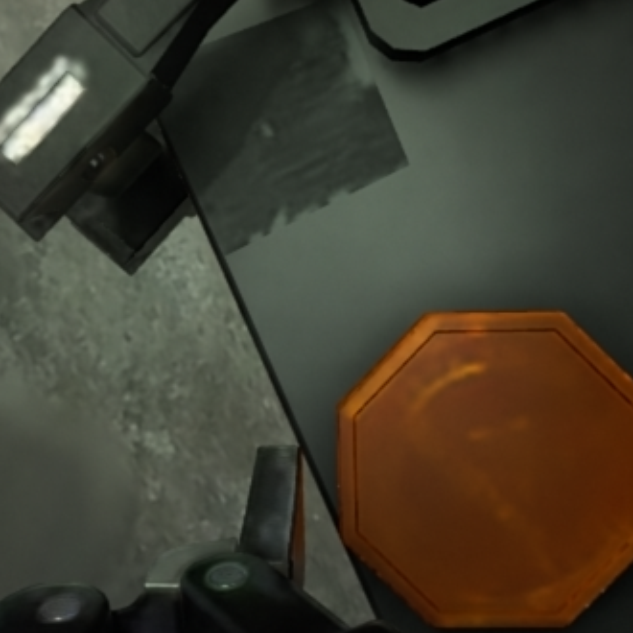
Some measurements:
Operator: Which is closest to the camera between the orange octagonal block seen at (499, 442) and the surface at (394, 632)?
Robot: the surface at (394, 632)
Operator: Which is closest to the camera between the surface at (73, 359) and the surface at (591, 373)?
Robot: the surface at (591, 373)
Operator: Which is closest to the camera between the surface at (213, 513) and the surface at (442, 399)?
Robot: the surface at (442, 399)
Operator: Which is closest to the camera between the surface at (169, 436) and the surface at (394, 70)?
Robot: the surface at (394, 70)
